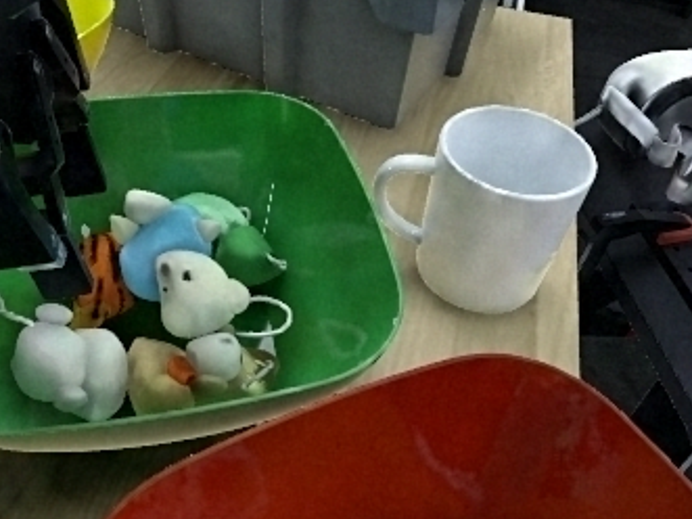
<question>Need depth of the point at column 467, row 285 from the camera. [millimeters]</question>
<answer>about 362 mm</answer>
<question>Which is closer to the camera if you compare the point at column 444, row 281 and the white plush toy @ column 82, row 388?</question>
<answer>the white plush toy @ column 82, row 388</answer>
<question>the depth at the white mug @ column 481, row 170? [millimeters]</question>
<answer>about 392 mm</answer>
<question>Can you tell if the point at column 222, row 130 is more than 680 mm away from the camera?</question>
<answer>no</answer>
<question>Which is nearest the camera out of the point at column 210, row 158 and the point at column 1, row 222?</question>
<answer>the point at column 1, row 222</answer>
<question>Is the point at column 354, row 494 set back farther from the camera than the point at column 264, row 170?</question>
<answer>no</answer>
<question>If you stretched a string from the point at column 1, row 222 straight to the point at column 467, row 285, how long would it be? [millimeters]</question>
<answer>about 235 mm</answer>
